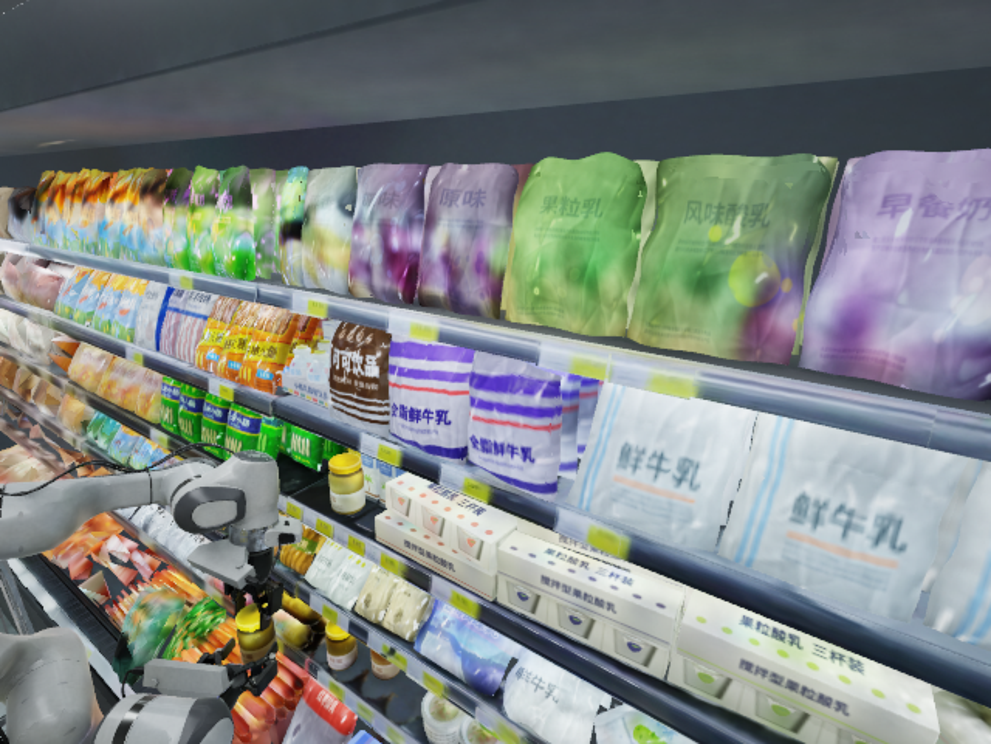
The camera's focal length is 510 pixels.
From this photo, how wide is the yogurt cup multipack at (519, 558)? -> 7.5 centimeters.
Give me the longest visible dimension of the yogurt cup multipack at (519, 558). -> 26.9 centimeters.
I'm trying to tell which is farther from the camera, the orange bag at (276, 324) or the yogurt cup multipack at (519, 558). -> The orange bag.
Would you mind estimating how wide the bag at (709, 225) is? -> 16.1 centimeters.
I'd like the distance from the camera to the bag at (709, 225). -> 54.0 centimeters.
